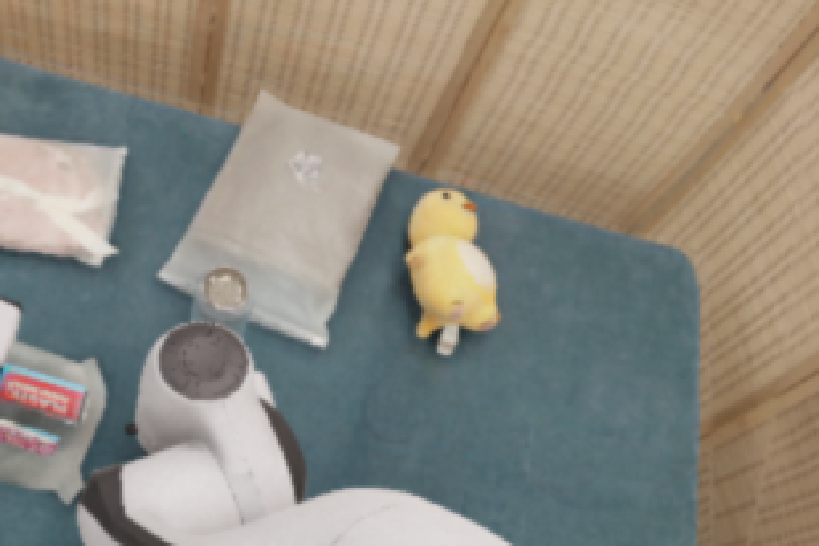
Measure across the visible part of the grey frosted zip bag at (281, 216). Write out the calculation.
True size ~ 22.0 cm
Edges: (212, 188), (357, 247)
Size in pixels = sqrt((357 - 212)**2 + (247 - 188)**2) = 157 px
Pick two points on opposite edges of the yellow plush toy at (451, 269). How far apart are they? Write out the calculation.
True size ~ 10.8 cm
Edges: (410, 276), (490, 264)
Size in pixels = sqrt((490 - 410)**2 + (276 - 264)**2) = 81 px
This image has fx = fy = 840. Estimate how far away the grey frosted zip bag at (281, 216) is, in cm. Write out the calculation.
Depth = focal length * true size / size in pixels = 840 * 22.0 / 157 = 117.7 cm
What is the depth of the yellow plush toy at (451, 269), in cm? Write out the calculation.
Depth = focal length * true size / size in pixels = 840 * 10.8 / 81 = 112.0 cm
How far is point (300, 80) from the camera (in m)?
1.65
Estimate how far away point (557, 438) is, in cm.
108.4
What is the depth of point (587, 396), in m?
1.13
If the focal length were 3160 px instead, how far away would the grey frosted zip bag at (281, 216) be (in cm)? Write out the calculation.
Depth = focal length * true size / size in pixels = 3160 * 22.0 / 157 = 442.8 cm
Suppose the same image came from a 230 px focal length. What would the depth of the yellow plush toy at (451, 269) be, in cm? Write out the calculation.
Depth = focal length * true size / size in pixels = 230 * 10.8 / 81 = 30.7 cm
